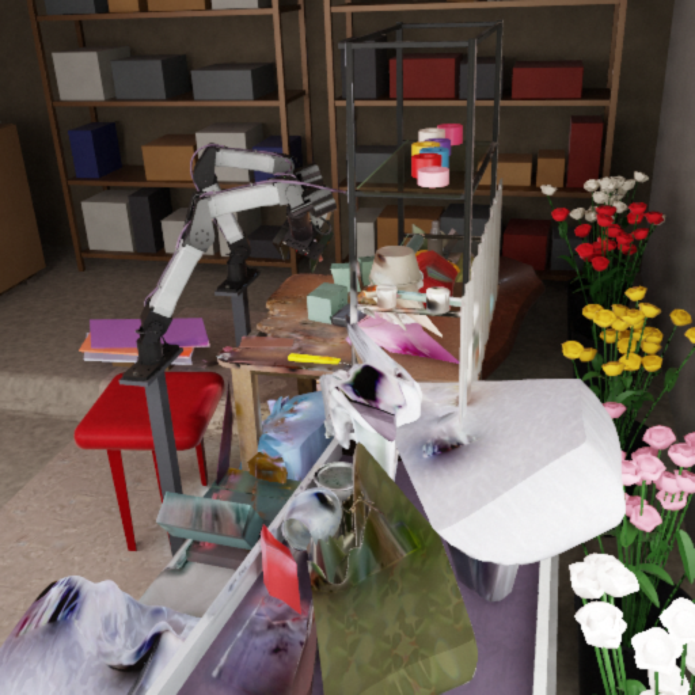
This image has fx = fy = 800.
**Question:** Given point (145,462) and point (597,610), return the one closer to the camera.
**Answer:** Point (597,610)

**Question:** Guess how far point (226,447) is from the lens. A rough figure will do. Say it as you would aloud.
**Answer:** Two hundred seventeen centimetres

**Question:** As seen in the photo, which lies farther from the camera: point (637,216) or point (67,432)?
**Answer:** Point (67,432)

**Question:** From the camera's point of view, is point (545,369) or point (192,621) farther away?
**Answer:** Point (545,369)

